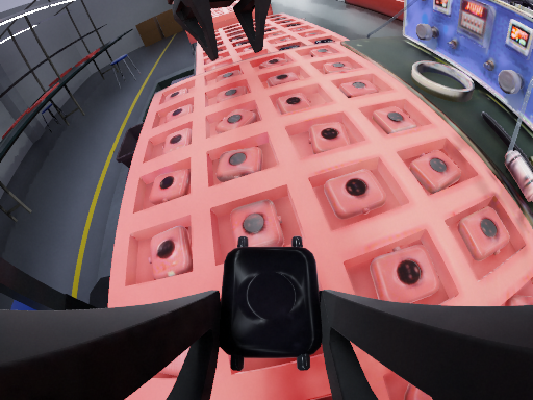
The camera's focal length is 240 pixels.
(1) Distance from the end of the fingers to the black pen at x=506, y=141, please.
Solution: Approximately 0.257 m.
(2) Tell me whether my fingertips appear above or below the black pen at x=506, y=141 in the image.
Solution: Below.
